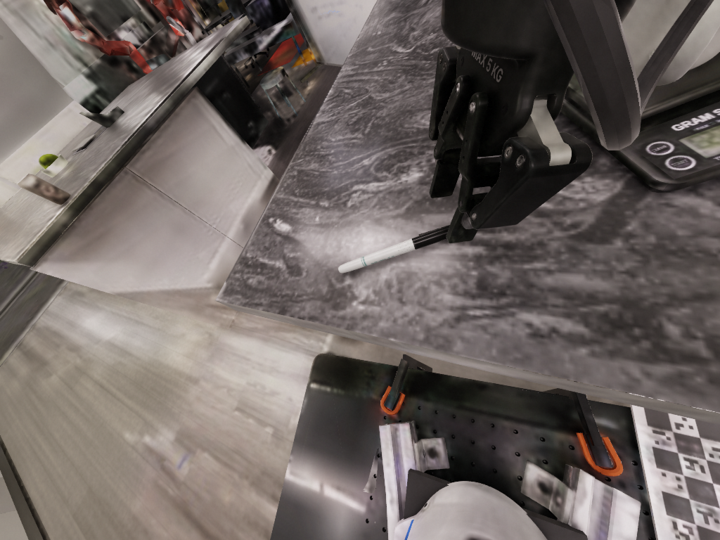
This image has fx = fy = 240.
Prompt: If you stretched a string from the brownish-grey container located at (x=31, y=183) straight to the marker located at (x=401, y=247), how long would it be?
Response: 153 centimetres.

Prompt: Depth estimate for the brownish-grey container located at (x=31, y=183), please.
Response: 94 centimetres.

Prompt: What's farther from the viewpoint: pixel (x=544, y=81) or pixel (x=707, y=172)?
Response: Pixel (x=707, y=172).

Prompt: quick q: pixel (x=706, y=35) farther from cam than pixel (x=522, y=184)?
Response: Yes.

Prompt: Work out how far the marker located at (x=401, y=247) is from the camera's viewpoint.
Response: 25 centimetres.

